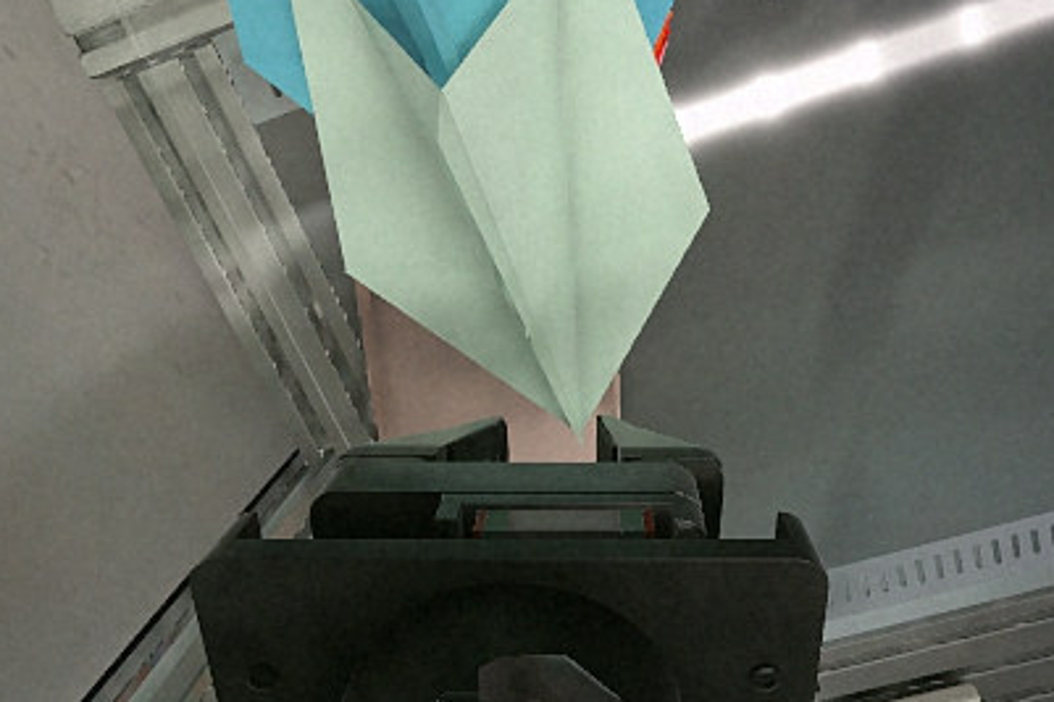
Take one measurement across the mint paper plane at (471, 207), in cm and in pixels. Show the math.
Actual span ≈ 13.2 cm
Opposite edges: (339, 236), (693, 161)
Span in pixels = sqrt((693 - 339)^2 + (236 - 161)^2) = 362 px
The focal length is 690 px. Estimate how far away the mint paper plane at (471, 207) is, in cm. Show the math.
Depth = focal length * actual span / span in pixels = 690 * 13.2 / 362 = 25.2 cm
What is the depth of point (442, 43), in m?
0.18
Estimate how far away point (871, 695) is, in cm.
44.3
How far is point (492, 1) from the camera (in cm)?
20.2
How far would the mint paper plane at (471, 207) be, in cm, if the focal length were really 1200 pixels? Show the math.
Depth = focal length * actual span / span in pixels = 1200 * 13.2 / 362 = 43.8 cm
